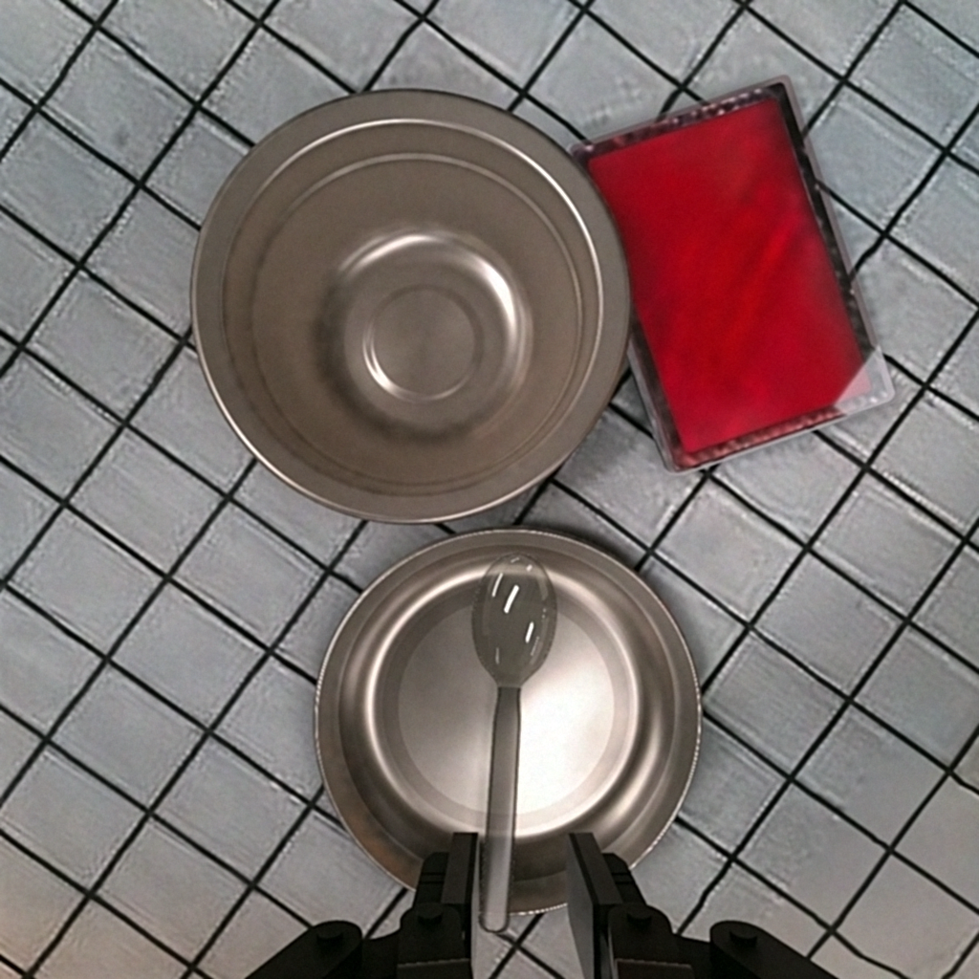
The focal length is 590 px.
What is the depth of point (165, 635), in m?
0.224
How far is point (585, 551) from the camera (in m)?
0.215
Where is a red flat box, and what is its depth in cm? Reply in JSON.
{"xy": [741, 244], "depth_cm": 21.2}
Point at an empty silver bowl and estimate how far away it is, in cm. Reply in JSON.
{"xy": [394, 268], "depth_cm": 22.3}
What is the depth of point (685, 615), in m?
0.227
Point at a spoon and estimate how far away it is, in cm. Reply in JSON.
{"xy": [513, 626], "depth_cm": 22.3}
